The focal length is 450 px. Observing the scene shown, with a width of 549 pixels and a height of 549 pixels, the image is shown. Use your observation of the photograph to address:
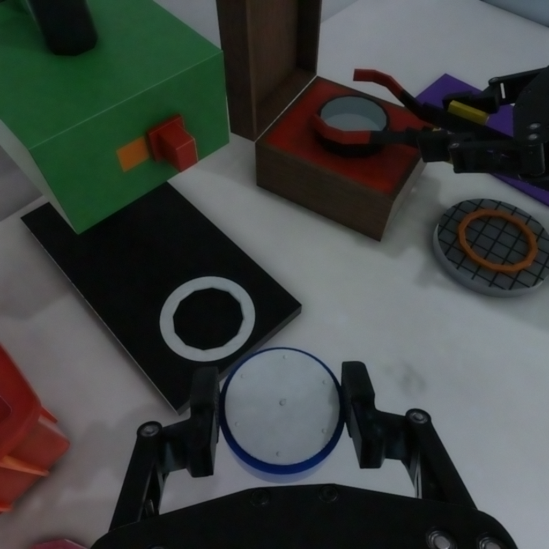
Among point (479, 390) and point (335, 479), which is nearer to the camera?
point (335, 479)

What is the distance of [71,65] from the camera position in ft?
0.583

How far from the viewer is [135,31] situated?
19.0cm

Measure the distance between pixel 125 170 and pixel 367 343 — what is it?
7.44 inches

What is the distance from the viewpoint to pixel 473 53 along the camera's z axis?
1.583 feet

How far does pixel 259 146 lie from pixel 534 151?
0.182 metres

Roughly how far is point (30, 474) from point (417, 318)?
252 mm

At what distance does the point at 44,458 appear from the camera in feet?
0.805

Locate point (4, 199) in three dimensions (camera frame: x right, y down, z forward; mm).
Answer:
(-207, -57, 347)

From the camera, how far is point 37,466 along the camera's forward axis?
0.802 ft

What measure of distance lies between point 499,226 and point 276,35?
21.9 centimetres

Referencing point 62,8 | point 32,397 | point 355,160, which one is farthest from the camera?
point 355,160

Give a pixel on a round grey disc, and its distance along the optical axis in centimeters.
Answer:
(475, 230), 33.7 centimeters

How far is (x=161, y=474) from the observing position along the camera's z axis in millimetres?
131

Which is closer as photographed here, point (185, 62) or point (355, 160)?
point (185, 62)

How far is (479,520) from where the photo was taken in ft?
0.327

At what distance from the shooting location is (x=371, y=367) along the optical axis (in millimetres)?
292

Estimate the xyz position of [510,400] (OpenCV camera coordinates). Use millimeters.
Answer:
(147, 78, 281)
